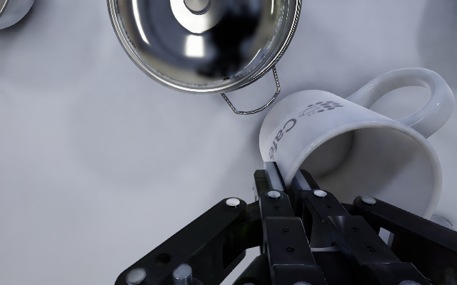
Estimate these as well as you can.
The sideways and vertical offset from the gripper's axis to the silver pot @ (295,8) is 0.006 m right and 0.092 m up.
The silver pot @ (295,8) lies at roughly 0.146 m from the camera.
